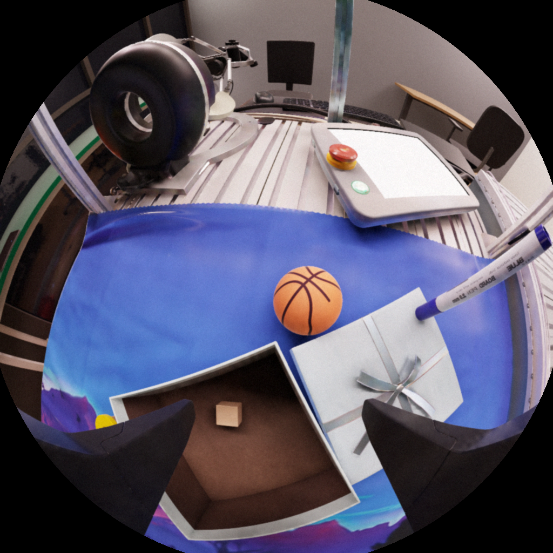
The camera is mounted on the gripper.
How far off is the spot at (x=82, y=270) from whoever took this picture?
0.224 metres
For this photo, is the small orange basketball @ (x=317, y=309) or the teach pendant tablet @ (x=369, y=159) closer to the camera?
the small orange basketball
Depth check: which is nearer the camera, the spot at (x=408, y=206) or the spot at (x=135, y=409)?
the spot at (x=135, y=409)
Distance to the spot at (x=170, y=156) exceeds distance to the wooden cube @ (x=234, y=412) by how much?
0.103 metres
Find how much deeper the spot at (x=65, y=260) is than the spot at (x=132, y=253) in this image.
0.706 metres
How much distance separates the camera from the spot at (x=189, y=441)?
0.141 metres
